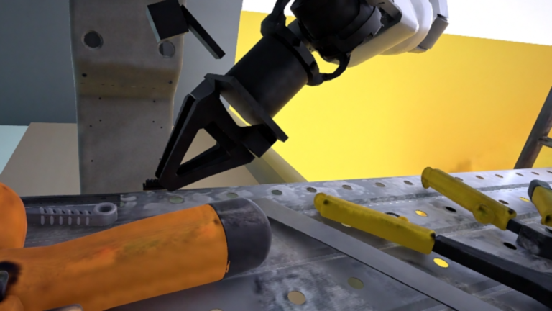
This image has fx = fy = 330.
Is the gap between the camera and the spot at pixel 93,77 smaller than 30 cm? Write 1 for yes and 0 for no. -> 0
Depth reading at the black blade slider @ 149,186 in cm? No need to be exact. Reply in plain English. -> I'd say 28 cm.
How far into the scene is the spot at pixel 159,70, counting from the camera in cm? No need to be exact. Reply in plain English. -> Somewhere near 63 cm.
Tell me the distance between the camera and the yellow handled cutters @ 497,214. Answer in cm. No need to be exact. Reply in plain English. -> The depth is 35 cm.
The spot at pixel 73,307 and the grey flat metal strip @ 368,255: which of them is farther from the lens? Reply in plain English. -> The more distant is the grey flat metal strip @ 368,255.
